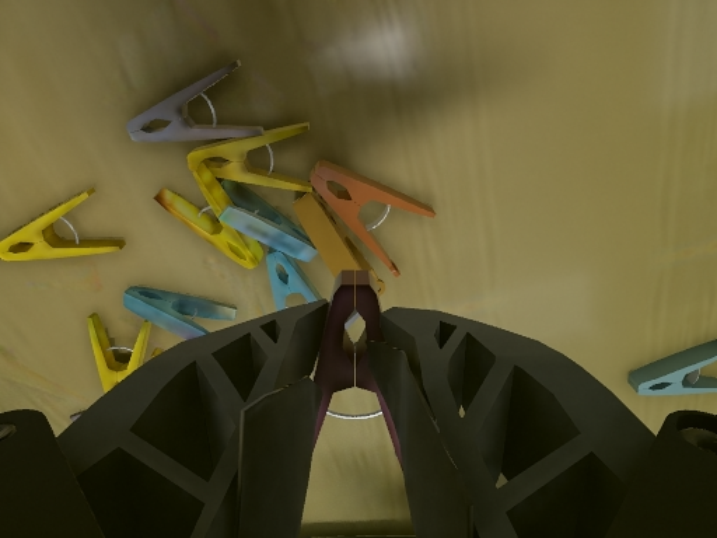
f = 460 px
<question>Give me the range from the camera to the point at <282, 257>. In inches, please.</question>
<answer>The depth is 8.9in.</answer>
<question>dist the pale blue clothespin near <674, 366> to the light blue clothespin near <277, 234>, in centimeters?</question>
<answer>About 25.5cm apart.</answer>
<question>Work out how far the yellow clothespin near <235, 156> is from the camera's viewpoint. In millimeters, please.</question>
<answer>Maybe 200mm.</answer>
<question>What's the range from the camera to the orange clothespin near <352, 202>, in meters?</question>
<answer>I'd estimate 0.211m.</answer>
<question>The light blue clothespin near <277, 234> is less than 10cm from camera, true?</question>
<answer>no</answer>
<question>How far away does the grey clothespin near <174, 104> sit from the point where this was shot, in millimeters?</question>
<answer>The camera is 188mm from the grey clothespin near <174, 104>.</answer>
